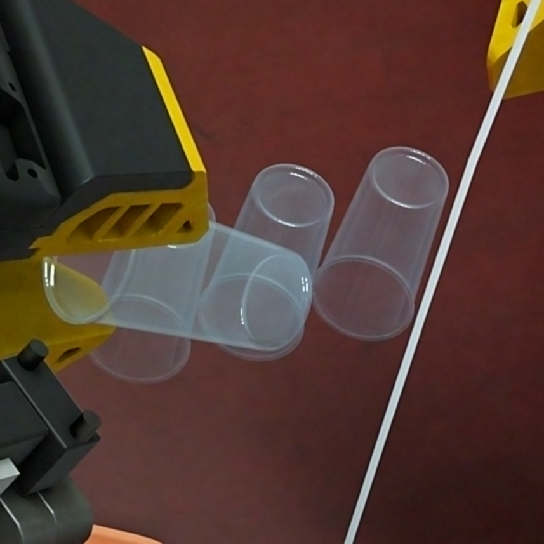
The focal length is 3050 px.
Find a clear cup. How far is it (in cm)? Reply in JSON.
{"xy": [382, 208], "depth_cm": 85.8}
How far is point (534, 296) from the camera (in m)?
0.918
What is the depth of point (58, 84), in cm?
60.5
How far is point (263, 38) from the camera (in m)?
0.968
